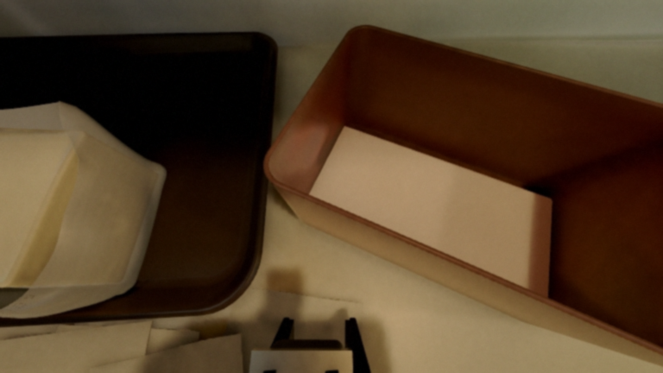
What is the separation between the fingertips and the paper towel @ (164, 336)? (in cm) Approx. 11.5 cm.
Figure out whether the spot at (546, 265) lies left or right of the hand. Right.
Are my fingertips within 70 cm of the spot at (123, 82)? Answer yes or no. Yes.
In the image seen by the wrist camera, must the arm shift upward or downward to aim at the spot at (93, 59)? Up.
Looking through the wrist camera, do I go up or down to face the spot at (546, 265) head-on? Up.
